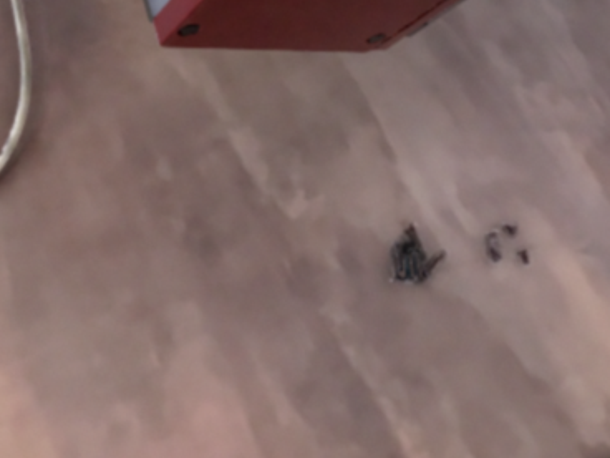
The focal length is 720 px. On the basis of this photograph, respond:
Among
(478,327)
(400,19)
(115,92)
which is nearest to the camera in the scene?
(400,19)

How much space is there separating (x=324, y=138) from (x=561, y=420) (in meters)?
0.13

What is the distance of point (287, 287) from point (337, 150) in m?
0.06

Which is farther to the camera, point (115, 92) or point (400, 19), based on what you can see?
point (115, 92)

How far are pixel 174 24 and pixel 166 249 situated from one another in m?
0.10

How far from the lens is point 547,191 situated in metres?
0.28

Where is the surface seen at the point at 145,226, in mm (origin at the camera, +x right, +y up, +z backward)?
(-54, 1, -243)

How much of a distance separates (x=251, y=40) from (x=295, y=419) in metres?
0.11

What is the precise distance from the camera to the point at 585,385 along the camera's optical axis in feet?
0.79

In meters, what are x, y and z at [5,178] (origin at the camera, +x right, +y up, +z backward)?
(-0.102, 0.017, -0.243)

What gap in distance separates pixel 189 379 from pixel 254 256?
48mm

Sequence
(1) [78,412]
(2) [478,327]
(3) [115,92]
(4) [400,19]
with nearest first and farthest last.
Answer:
(4) [400,19] < (1) [78,412] < (2) [478,327] < (3) [115,92]

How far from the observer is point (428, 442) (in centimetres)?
22.3

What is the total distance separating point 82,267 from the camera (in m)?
0.23

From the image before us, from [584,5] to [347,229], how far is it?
0.16 m

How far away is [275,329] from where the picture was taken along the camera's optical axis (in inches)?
9.17

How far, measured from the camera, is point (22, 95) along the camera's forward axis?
245 millimetres

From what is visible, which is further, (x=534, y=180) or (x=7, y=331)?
(x=534, y=180)

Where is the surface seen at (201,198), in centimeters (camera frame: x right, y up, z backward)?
(-3.6, 1.1, -25.1)

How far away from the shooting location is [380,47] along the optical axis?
20.4 centimetres

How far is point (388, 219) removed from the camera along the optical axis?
25.9 centimetres

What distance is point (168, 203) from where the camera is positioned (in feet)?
0.81
